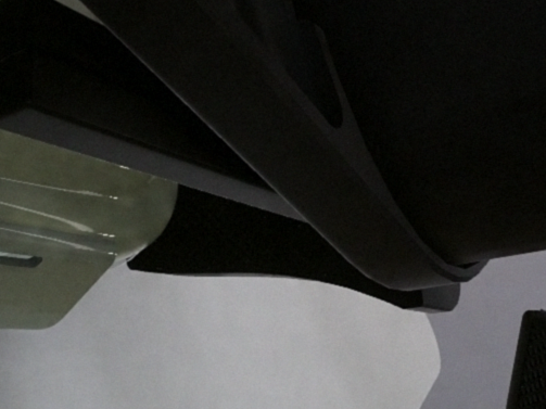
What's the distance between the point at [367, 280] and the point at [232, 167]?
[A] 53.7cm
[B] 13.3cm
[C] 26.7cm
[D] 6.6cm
[D]
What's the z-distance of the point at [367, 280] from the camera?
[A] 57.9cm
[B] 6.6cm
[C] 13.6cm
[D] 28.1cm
[C]
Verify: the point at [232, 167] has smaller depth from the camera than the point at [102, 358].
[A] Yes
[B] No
[A]
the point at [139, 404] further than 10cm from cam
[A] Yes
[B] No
[A]
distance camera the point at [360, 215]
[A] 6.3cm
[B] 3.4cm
[A]
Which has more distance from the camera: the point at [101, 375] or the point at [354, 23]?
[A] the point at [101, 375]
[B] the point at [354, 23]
[A]
